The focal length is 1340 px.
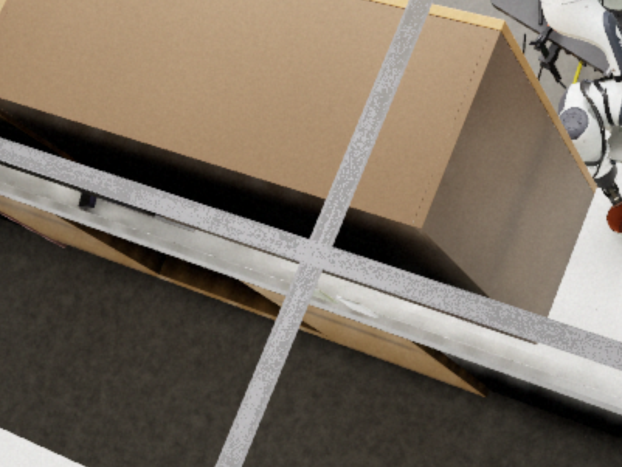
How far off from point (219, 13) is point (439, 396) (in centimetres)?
217.0

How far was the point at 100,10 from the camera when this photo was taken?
7.617ft

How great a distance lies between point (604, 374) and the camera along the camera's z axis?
3.070 metres

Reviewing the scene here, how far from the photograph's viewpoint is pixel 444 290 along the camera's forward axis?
126.6cm

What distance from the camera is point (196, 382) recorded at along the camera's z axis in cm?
446.9

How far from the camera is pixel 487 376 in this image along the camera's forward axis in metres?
3.617

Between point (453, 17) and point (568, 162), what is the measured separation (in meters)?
0.537

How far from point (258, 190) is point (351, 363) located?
2144 millimetres

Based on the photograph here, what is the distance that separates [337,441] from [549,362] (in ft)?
4.069

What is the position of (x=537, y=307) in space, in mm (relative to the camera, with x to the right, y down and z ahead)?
(436, 143, 2566)

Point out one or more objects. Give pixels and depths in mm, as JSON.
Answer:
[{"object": "wooden cabinet", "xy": [507, 31], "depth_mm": 2041}]

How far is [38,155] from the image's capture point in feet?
4.914

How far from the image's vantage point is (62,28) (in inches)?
92.14

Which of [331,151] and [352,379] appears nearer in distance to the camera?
[331,151]

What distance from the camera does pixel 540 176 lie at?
2363 millimetres

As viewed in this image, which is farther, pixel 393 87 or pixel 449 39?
pixel 449 39

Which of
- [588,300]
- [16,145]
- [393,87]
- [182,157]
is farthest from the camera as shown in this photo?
[588,300]

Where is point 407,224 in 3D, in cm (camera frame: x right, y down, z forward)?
(14.3, -1.4, 197.7)
